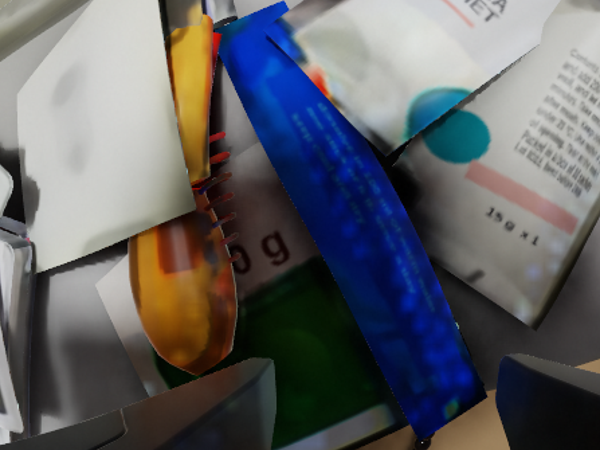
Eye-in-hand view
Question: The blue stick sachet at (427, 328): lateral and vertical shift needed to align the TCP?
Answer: In the wrist camera view, aligning the jaws with the blue stick sachet at (427, 328) takes a move of 0.4 in right and 0.2 in up.

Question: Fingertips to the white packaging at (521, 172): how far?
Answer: The gap between the jaw tips and the white packaging at (521, 172) is about 2.1 in.

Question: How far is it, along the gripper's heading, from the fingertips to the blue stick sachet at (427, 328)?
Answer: The approach depth from the fingertips to the blue stick sachet at (427, 328) is about 0.6 in.

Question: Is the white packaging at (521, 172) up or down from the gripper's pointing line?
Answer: In the gripper's frame, pointing straight at the white packaging at (521, 172) requires the gripper to move up.

